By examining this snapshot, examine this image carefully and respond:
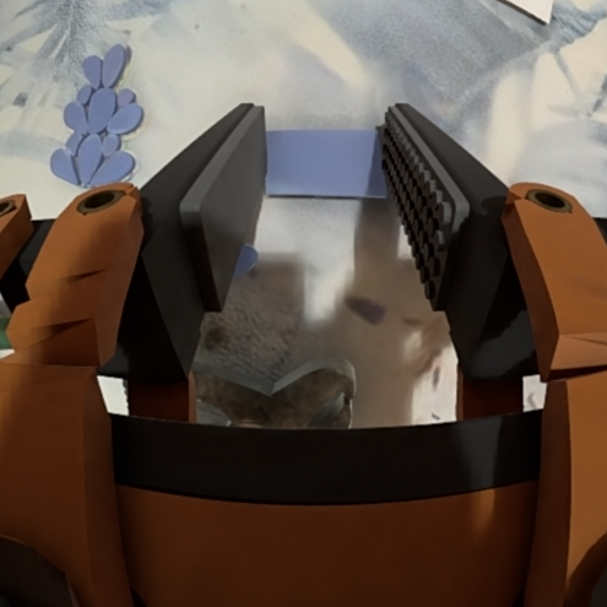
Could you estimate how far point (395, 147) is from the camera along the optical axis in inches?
3.25

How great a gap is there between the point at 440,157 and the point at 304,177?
5.4cm

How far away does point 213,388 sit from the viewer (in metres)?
0.11

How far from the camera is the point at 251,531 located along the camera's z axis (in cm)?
1.8

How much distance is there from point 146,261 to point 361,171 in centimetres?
8.1

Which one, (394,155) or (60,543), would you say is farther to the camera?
(394,155)

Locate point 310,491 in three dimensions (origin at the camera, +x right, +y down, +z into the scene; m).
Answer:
(0.000, 0.011, 0.020)

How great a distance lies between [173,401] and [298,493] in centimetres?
3.6

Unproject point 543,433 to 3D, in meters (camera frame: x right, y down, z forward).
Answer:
(0.015, 0.009, 0.020)

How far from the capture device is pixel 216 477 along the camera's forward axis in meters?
0.02

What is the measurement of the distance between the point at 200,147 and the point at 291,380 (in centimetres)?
6.8

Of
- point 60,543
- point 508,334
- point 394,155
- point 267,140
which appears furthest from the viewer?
point 267,140

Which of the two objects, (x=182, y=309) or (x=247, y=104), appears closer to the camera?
(x=182, y=309)

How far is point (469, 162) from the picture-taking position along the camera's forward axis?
56 mm

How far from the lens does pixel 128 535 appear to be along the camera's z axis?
0.69 inches

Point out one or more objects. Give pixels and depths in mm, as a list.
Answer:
- periwinkle-blue petal (86,156): 112 mm
- small blue rectangular tile (298,158): 105 mm

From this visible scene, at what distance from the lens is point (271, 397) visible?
105 millimetres

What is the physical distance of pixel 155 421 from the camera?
0.02m
